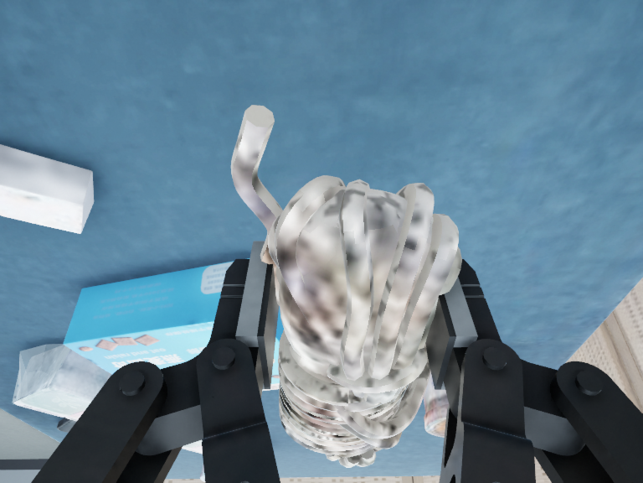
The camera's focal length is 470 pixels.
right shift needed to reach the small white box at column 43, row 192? No.
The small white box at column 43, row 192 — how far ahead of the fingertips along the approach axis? Around 12.0 centimeters.
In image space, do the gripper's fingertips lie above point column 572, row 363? Yes.
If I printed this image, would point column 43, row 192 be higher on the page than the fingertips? Yes.
